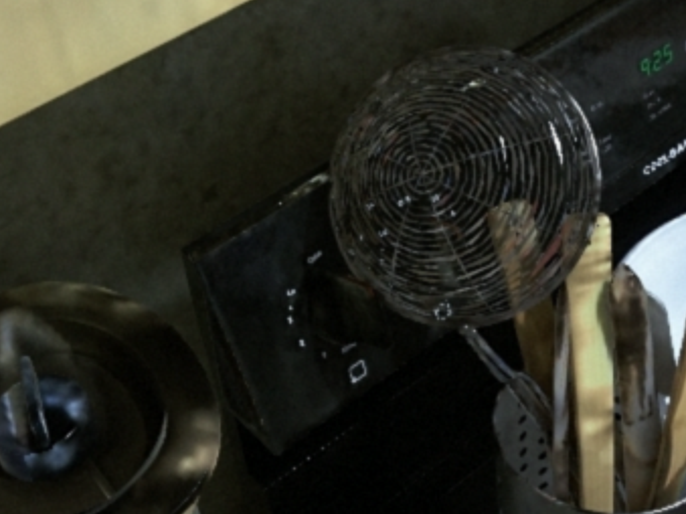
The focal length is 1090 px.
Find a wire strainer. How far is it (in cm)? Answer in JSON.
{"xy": [393, 302], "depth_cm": 62.1}
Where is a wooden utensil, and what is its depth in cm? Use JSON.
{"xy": [589, 334], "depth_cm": 59.8}
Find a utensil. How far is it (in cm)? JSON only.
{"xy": [561, 440], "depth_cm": 61.5}
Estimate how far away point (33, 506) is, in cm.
51.6
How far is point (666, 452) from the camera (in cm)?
59.6
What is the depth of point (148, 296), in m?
0.726
